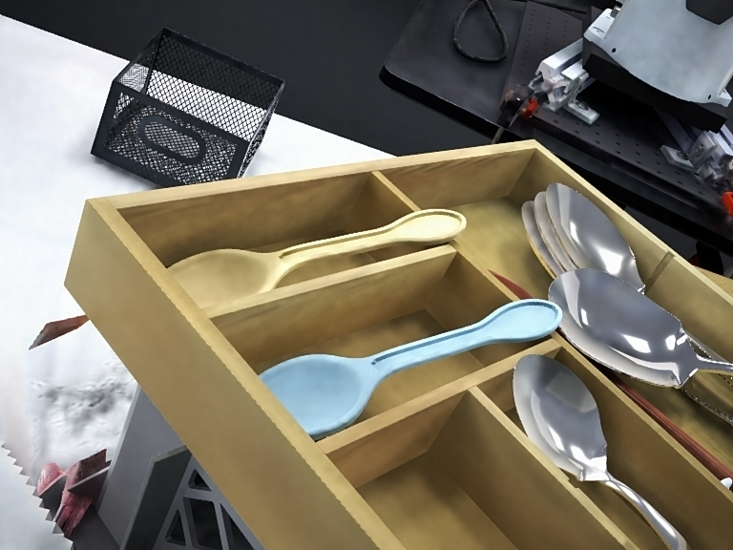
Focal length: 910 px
Input: The light blue plastic utensil at [320, 380] or the point at [276, 450]: which one is farther away from the camera?
Output: the light blue plastic utensil at [320, 380]
Input: The yellow utensil at [231, 281] or the black mesh basket at [234, 171]: which one is farther away from the camera?
Output: the black mesh basket
Input: The silver spoon at [621, 319] or the silver utensil at [542, 396]: which one is farther away from the camera?
Output: the silver spoon
